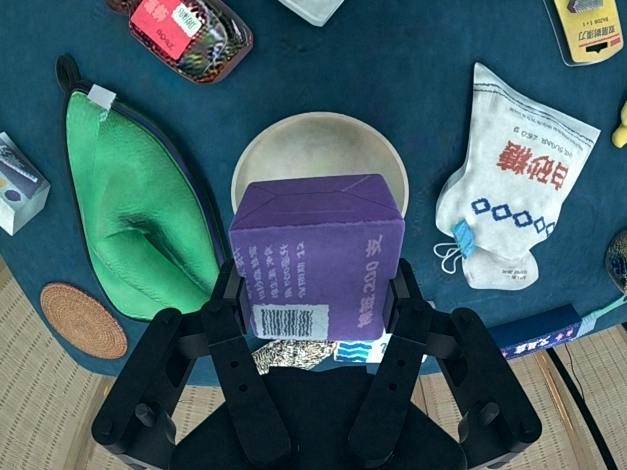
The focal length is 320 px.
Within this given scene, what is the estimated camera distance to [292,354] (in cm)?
32.6

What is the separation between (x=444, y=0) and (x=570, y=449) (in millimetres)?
1186

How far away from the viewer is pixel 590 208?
27.8cm

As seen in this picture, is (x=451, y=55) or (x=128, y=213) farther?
(x=128, y=213)

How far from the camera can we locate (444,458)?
6.8 cm

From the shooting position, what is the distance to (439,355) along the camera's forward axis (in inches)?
4.58

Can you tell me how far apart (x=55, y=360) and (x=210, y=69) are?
92.7 centimetres

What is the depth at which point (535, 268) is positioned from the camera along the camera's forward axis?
26.9 centimetres

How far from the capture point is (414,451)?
2.78 inches

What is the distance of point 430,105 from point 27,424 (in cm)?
102.4

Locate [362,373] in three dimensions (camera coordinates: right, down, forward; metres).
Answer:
(0.015, 0.043, 0.095)

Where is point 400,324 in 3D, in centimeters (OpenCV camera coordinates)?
(3.1, 3.2, 10.9)

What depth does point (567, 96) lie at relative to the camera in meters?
0.215

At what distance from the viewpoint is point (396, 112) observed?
0.776ft

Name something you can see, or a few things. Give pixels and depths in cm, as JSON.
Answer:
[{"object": "white bag", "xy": [528, 193], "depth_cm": 21.7}, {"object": "round woven coaster", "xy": [88, 326], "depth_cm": 37.6}, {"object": "razor", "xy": [596, 20], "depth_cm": 16.2}, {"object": "dark blue box", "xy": [544, 333], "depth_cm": 33.7}, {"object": "purple box", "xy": [355, 232], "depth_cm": 11.9}]

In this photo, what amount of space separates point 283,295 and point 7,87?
35.7 cm

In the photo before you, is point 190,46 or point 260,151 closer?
point 190,46
